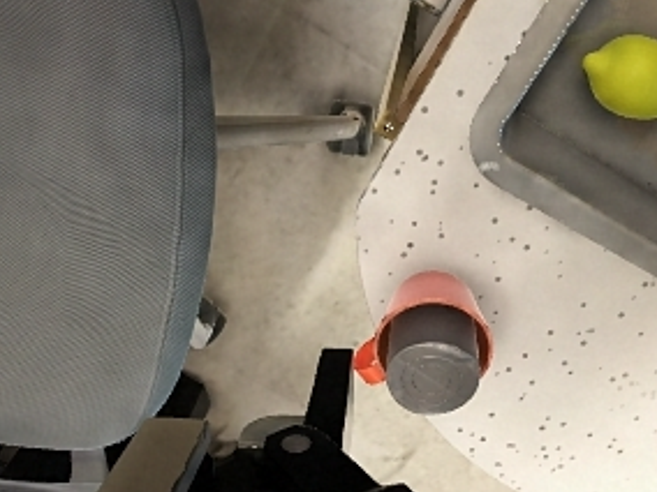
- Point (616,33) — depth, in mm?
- I'd estimate 363 mm.
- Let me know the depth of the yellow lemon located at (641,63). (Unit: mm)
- Roughly 332 mm.
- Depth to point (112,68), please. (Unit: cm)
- 45.7 cm.
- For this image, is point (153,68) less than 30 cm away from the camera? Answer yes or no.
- No.
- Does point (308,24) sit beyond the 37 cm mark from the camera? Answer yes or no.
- Yes.
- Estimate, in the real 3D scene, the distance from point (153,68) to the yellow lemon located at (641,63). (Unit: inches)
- 11.3 in
